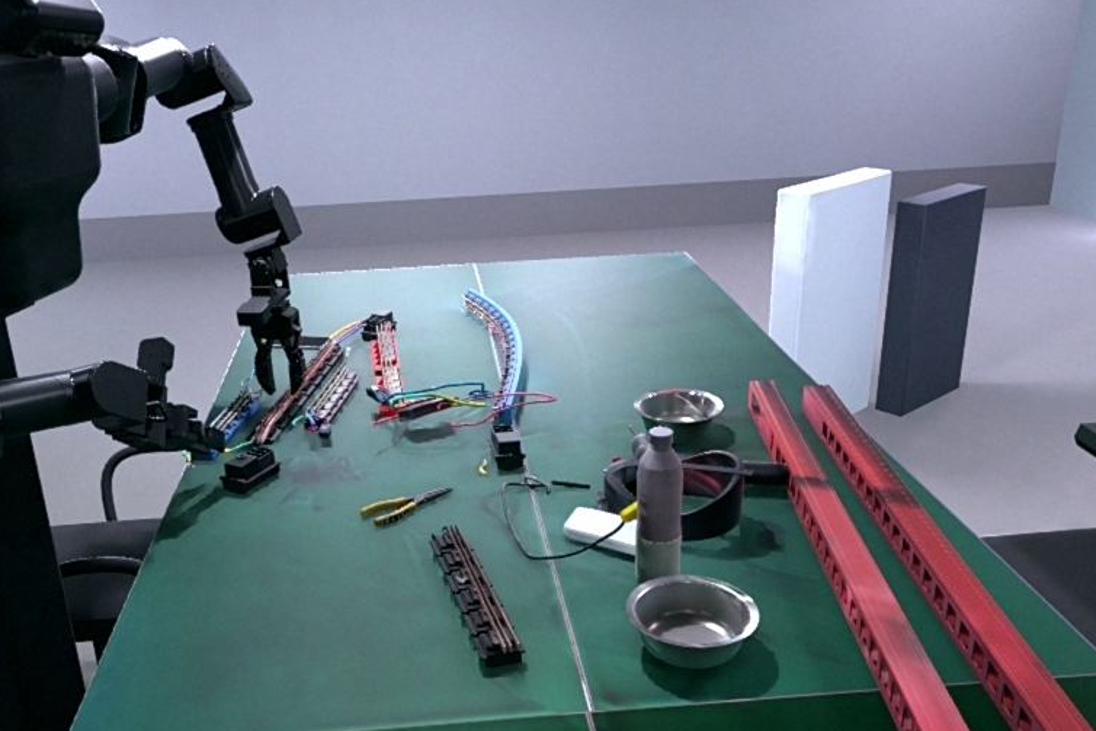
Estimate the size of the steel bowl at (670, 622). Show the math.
Real size ≈ 15.1 cm
Edge pixels: (630, 622), (758, 622)
Apparent size = 758 - 630 = 128 px
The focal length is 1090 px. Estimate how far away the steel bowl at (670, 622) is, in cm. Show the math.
Depth = focal length · real size / apparent size = 1090 · 15.1 / 128 = 128.6 cm
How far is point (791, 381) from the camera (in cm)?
215.8
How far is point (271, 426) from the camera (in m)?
1.994
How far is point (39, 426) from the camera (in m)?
1.427
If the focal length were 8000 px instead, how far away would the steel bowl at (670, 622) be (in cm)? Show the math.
Depth = focal length · real size / apparent size = 8000 · 15.1 / 128 = 943.8 cm
